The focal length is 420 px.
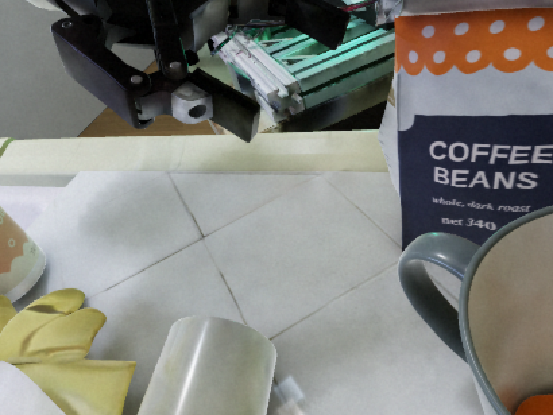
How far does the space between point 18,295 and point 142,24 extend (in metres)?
0.23

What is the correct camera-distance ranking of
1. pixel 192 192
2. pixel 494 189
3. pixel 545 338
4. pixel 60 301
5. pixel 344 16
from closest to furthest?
1. pixel 545 338
2. pixel 494 189
3. pixel 344 16
4. pixel 60 301
5. pixel 192 192

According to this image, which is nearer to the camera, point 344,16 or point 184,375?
point 184,375

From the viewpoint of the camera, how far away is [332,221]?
0.990 feet

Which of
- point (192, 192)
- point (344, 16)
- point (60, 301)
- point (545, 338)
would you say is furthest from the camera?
point (192, 192)

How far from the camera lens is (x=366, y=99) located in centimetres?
49.9

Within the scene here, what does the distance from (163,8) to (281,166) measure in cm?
18.0

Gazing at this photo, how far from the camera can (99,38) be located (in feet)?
0.65

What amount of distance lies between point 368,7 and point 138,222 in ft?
1.23

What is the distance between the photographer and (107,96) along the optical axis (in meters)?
0.20

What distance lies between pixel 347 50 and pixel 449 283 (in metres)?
0.33

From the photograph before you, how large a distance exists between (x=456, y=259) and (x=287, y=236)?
16.6cm

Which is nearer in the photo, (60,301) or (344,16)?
(344,16)

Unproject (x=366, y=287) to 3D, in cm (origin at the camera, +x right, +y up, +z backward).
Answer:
(5.4, -4.9, -25.4)

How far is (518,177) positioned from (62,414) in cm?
24.2

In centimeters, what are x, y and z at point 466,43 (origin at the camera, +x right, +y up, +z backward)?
(7.9, 6.8, -17.5)

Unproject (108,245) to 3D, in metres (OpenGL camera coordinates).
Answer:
(-0.140, -0.032, -0.348)

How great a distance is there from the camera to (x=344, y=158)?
0.35 m

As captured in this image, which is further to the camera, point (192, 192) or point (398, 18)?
point (192, 192)

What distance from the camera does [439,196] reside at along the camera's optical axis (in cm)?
22.0

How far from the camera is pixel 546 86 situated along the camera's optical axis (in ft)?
0.56

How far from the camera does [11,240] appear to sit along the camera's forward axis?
313 mm

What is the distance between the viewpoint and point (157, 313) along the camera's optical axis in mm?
283
